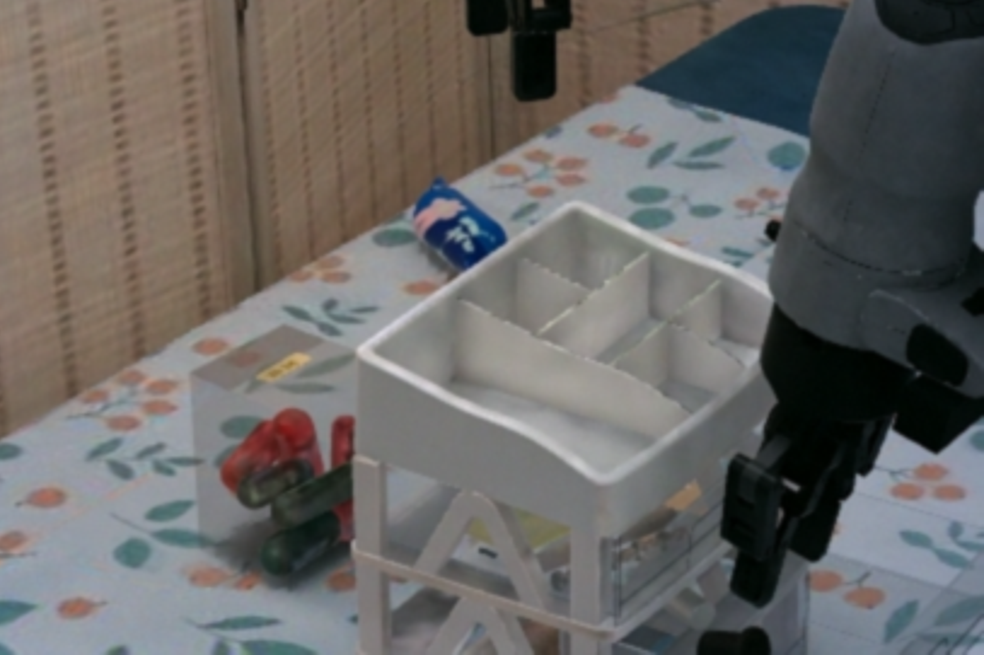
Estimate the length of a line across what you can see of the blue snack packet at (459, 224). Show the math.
True size ≈ 4.1 cm
Opposite edges: (436, 251), (476, 205)
Size in pixels = √((476 - 436)² + (251 - 205)²) = 61 px
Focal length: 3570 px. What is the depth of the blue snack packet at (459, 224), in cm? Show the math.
Depth = focal length · true size / size in pixels = 3570 · 4.1 / 61 = 240.0 cm
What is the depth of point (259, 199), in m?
2.661
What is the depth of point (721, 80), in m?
2.712
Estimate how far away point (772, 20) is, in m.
2.817
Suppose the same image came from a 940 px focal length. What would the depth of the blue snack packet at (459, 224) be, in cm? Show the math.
Depth = focal length · true size / size in pixels = 940 · 4.1 / 61 = 63.2 cm
